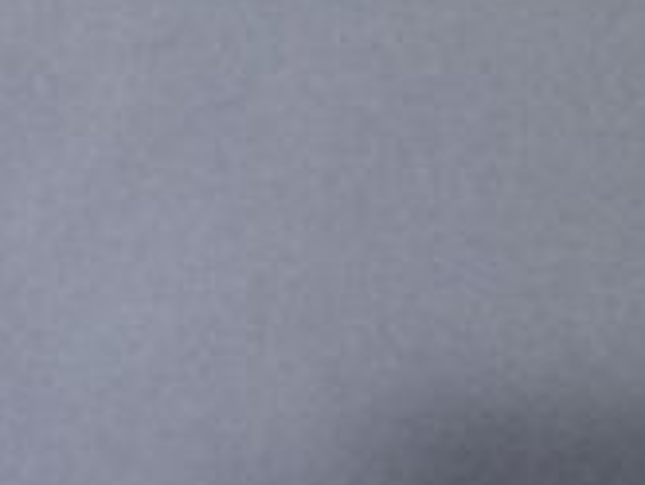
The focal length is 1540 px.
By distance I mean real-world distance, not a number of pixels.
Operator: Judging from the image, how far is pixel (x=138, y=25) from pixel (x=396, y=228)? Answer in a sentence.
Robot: They're about 0.040 m apart.
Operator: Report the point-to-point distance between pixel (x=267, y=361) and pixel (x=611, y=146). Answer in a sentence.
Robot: I get 0.048 m.
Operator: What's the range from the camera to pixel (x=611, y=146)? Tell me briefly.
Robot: Roughly 0.194 m from the viewpoint.
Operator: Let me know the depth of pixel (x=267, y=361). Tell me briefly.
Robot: Maybe 0.190 m.
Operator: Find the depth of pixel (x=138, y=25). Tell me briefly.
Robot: Looks like 0.184 m.
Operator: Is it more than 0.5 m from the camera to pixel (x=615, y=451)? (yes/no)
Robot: No
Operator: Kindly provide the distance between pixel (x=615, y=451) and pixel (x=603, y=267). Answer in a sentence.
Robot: My estimate is 0.023 m.
